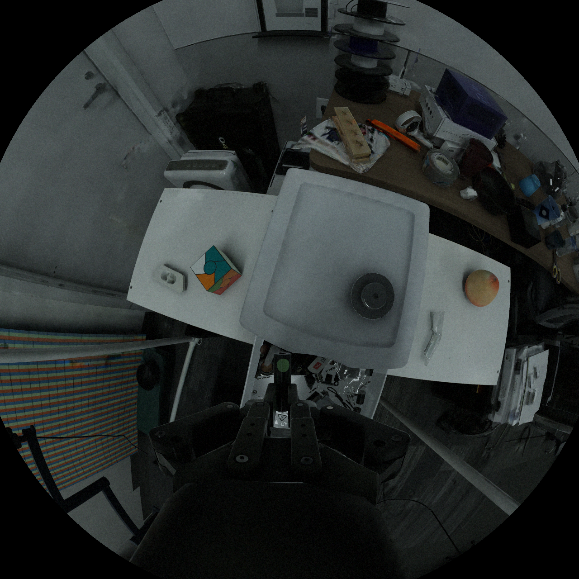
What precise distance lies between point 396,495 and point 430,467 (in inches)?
12.42

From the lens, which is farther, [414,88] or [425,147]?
[414,88]

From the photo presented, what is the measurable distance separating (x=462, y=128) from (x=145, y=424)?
199.1 cm

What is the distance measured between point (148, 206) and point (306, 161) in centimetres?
95.1

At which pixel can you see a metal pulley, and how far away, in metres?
(377, 303), 0.186 metres

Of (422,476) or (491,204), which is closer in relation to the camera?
(491,204)

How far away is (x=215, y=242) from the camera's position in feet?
1.364

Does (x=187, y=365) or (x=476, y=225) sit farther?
(x=187, y=365)

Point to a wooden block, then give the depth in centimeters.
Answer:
(359, 149), 45.6 centimeters

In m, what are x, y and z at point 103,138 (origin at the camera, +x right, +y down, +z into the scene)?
(-0.856, -0.697, 0.562)

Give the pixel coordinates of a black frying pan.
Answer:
[500, 200]

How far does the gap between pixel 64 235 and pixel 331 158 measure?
110.8cm

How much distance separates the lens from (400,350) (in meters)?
0.195

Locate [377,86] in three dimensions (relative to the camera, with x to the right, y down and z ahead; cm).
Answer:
(29.8, -69.2, 46.6)

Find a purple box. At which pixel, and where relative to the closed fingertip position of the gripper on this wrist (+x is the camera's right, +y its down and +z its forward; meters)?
(461, 116), offset (0.465, -0.549, 0.150)

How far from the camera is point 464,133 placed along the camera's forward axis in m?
0.361

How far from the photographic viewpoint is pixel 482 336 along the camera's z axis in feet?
1.110

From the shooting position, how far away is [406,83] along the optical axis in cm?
48.9

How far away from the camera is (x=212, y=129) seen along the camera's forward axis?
88.2 cm

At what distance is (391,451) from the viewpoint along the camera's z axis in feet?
0.232

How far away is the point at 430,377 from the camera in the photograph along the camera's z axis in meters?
0.341
